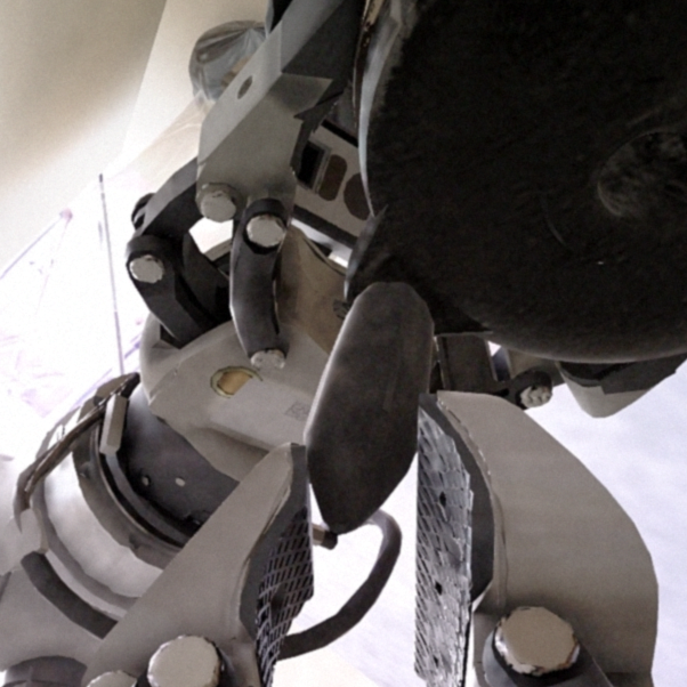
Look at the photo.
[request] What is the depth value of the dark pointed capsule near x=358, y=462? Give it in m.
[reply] 0.119 m.
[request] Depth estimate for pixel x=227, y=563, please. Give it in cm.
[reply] 10.3 cm.
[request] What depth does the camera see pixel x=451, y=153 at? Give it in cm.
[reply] 12.9 cm.
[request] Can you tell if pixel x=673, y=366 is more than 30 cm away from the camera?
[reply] No.
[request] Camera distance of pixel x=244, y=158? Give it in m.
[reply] 0.158 m.
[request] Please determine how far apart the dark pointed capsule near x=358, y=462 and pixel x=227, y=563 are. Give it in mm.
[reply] 26 mm.
